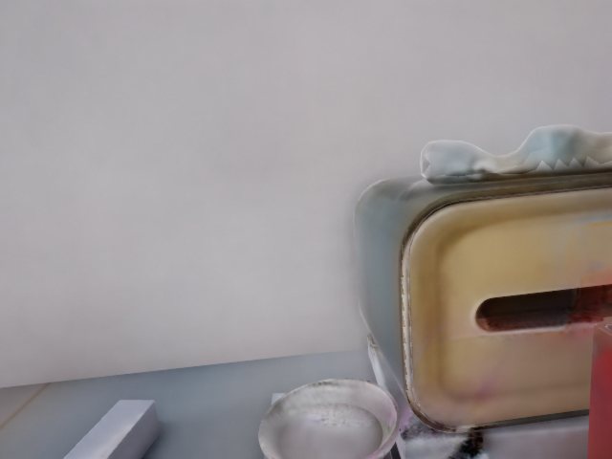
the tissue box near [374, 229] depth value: 23.6 centimetres
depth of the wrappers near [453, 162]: 19.8 centimetres
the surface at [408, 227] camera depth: 18.5 centimetres
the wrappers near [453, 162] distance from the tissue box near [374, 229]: 6.1 centimetres
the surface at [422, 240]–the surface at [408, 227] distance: 1.0 centimetres
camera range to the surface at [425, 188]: 21.4 centimetres
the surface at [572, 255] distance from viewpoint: 19.8 centimetres
